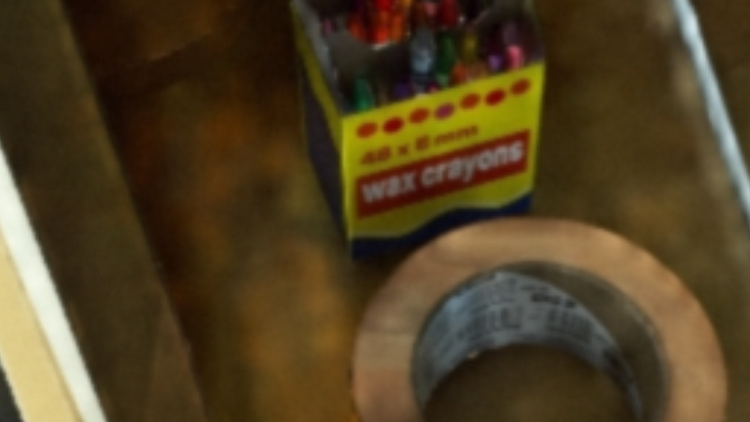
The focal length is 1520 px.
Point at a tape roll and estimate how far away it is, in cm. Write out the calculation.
Location: (423, 312)
Edges: (352, 413), (726, 413)
Apparent size = 726 - 352 = 374 px
Real size ~ 11.5 cm
Distance from the camera = focal length * real size / apparent size = 1520 * 11.5 / 374 = 46.7 cm
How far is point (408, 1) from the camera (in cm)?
50.3
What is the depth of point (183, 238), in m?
0.560
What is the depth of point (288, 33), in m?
0.623
